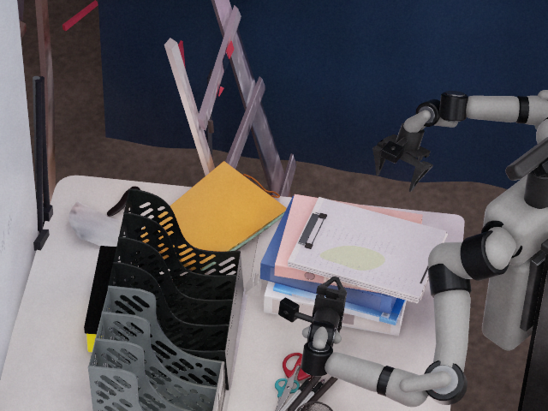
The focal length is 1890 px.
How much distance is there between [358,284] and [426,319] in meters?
0.25

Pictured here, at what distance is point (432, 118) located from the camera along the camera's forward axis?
4390mm

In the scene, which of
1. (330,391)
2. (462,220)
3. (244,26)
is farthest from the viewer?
(244,26)

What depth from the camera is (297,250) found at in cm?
439.5

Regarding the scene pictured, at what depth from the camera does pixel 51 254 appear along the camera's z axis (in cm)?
462.6

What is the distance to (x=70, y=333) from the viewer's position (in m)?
4.45

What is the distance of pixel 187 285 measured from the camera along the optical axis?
4555 mm

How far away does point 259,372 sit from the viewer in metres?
4.38

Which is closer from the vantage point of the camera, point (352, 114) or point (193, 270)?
point (193, 270)

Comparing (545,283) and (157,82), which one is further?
(157,82)

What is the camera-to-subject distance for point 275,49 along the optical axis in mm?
5626

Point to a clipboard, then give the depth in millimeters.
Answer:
(341, 228), 4449 millimeters

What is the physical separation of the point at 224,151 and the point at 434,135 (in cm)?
68.0

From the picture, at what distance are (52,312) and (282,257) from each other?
56.9cm

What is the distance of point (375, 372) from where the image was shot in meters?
4.02

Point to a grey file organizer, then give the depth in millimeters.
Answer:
(137, 393), 3999 millimeters

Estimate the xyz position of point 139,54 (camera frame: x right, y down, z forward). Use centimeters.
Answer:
(-40.8, -45.7, 571.9)

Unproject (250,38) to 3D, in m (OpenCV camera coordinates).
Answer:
(-0.070, -0.494, 5.607)

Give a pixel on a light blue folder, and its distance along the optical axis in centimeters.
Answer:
(361, 311), 442.3 centimeters

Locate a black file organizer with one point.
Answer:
(200,321)

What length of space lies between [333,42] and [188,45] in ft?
1.46
